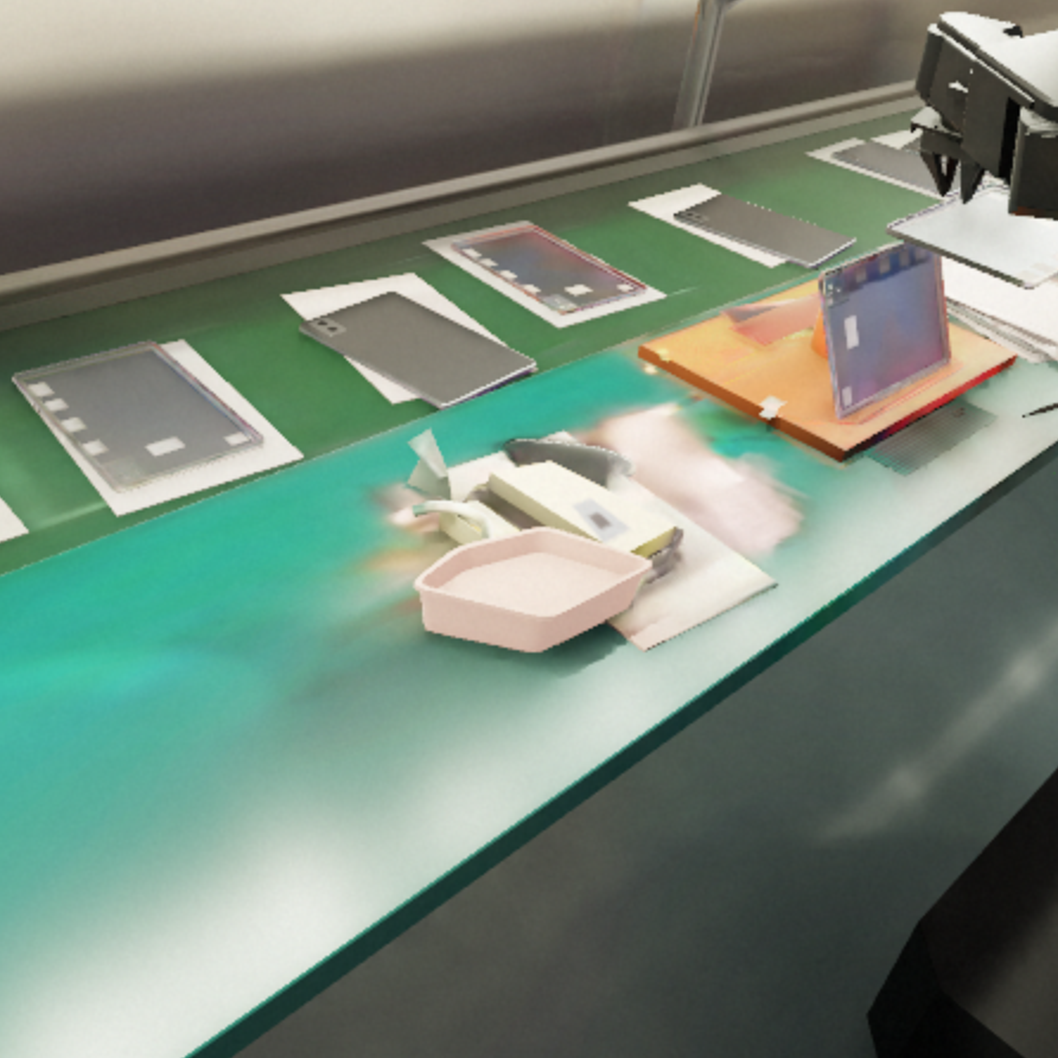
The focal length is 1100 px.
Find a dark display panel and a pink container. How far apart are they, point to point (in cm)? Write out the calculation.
Dark display panel: at (878, 345), depth ≈ 129.2 cm
Pink container: at (523, 589), depth ≈ 92.9 cm
Difference across the image ≈ 50.5 cm
Depth difference = 129.2 - 92.9 = 36.3 cm
Distance = sqrt(difference across the image^2 + depth difference^2) = sqrt(50.5^2 + 36.3^2) = 62.2 cm
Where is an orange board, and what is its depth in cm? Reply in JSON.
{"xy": [814, 421], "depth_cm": 124.3}
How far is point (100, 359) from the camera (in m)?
1.26
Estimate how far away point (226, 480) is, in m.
1.10
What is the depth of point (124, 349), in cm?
128.0
